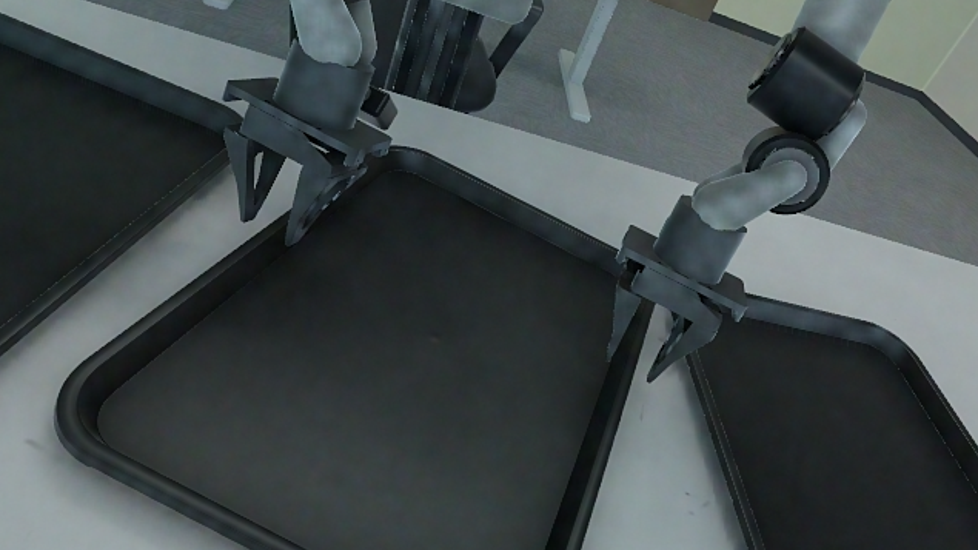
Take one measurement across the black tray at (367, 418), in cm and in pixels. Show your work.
Actual size ≈ 30.6 cm
Opposite edges: (198, 277), (600, 487)
Size in pixels = √((600 − 198)² + (487 − 277)²) = 454 px
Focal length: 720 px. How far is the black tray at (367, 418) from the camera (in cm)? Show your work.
Distance from the camera = focal length × actual size ÷ size in pixels = 720 × 30.6 ÷ 454 = 48.5 cm
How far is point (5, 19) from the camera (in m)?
0.625
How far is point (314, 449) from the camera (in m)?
0.442
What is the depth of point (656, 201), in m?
0.877
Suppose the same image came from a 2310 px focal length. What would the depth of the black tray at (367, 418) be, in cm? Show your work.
Distance from the camera = focal length × actual size ÷ size in pixels = 2310 × 30.6 ÷ 454 = 155.7 cm
